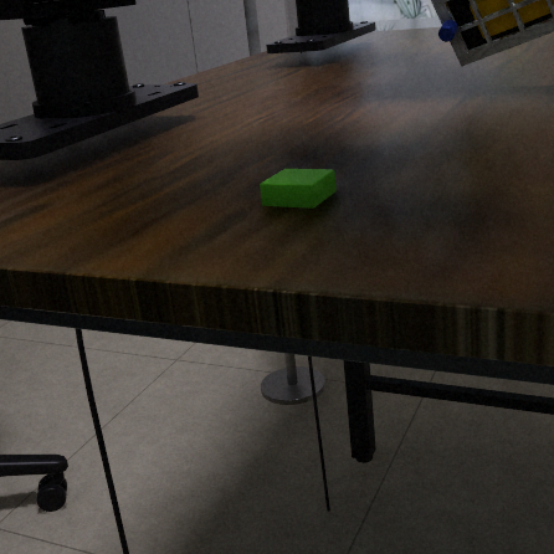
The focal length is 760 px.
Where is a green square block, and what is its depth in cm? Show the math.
Location: (301, 189)
Edges: (260, 188), (336, 188)
Size in the image = 336 - 260 = 76 px
Physical size ≈ 3.7 cm
Depth = focal length · physical size / size in the image = 760 · 3.7 / 76 = 37.0 cm
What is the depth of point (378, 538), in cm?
118.8
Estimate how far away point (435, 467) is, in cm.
133.6
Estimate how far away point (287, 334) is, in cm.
26.8
